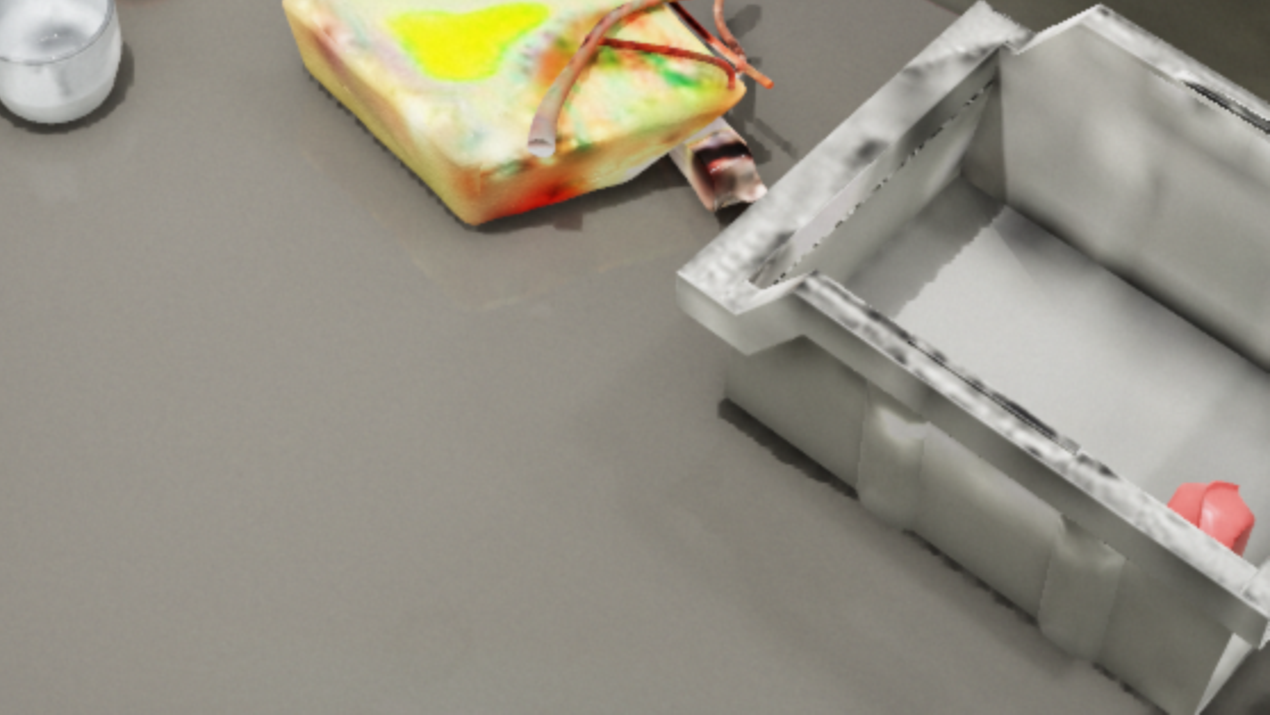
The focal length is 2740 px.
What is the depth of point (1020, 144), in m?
1.60
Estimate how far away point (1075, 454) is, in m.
1.32
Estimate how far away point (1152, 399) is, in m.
1.55
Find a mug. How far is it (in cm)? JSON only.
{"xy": [62, 7], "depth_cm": 170.9}
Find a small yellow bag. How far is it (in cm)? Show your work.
Position in the image: (490, 60)
Opposite edges: (352, 111), (746, 62)
Apparent size = √((746 - 352)² + (111 - 62)²) = 397 px
True size ≈ 24.0 cm
Distance from the camera = focal length × true size / apparent size = 2740 × 24.0 / 397 = 165.6 cm
